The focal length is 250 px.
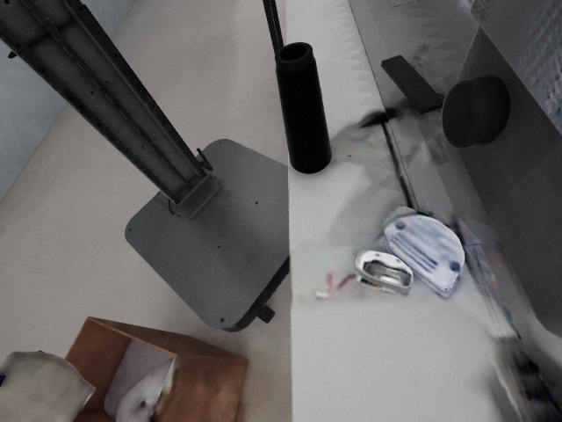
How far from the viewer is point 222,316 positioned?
63.6 centimetres

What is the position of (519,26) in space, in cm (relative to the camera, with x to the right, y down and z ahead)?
(12.7, -9.8, 13.3)

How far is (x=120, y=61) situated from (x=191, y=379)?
0.702 metres

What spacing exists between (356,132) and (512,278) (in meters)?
0.190

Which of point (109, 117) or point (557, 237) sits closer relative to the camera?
point (557, 237)

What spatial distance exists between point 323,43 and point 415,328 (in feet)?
1.343

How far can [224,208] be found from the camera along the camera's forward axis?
812 millimetres

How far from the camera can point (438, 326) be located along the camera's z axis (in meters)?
0.174

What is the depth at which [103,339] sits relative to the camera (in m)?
0.640

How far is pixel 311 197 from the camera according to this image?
0.823 ft

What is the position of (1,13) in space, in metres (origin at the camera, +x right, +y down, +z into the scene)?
(-0.448, -0.316, 0.401)

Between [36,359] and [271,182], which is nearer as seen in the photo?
[36,359]

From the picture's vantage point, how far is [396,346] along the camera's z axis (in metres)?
0.173

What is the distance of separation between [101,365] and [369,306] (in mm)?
765

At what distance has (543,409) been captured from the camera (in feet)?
0.469

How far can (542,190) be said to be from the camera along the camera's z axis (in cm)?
14.7

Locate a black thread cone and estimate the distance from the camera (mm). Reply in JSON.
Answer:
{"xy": [301, 94], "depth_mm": 193}

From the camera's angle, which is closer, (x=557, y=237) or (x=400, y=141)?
(x=557, y=237)
